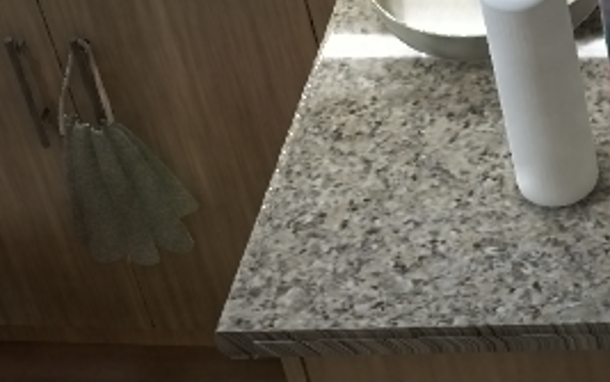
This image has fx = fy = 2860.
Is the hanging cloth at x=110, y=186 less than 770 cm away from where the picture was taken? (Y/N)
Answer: Y
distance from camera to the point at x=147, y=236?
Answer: 379 cm
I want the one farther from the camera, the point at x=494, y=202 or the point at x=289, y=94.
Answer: the point at x=289, y=94
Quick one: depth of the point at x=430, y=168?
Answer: 307 cm
